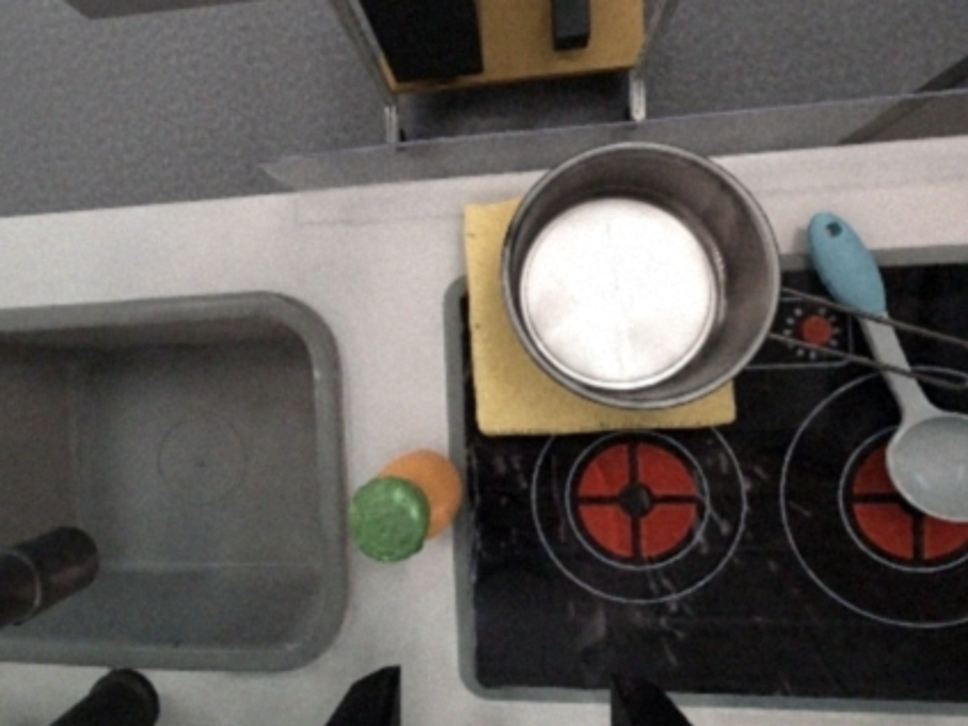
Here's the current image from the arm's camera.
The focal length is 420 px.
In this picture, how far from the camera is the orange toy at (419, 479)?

Along the camera's viewing axis, the orange toy at (419, 479) is 17.1 cm out.

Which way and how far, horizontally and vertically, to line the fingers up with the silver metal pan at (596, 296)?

The end effector points straight at the silver metal pan after shifting 4.2 cm to the right and 11.5 cm up.

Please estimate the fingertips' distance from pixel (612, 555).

From the fingertips, the distance to pixel (612, 555) comes to 9.7 cm.

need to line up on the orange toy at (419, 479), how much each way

Relative to where the gripper currently aims, the orange toy at (419, 479) lies 3.1 cm to the left and 4.0 cm up.

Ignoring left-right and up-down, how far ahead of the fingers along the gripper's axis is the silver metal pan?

Along the gripper's pointing direction, the silver metal pan lies ahead of the fingertips by 7.0 cm.

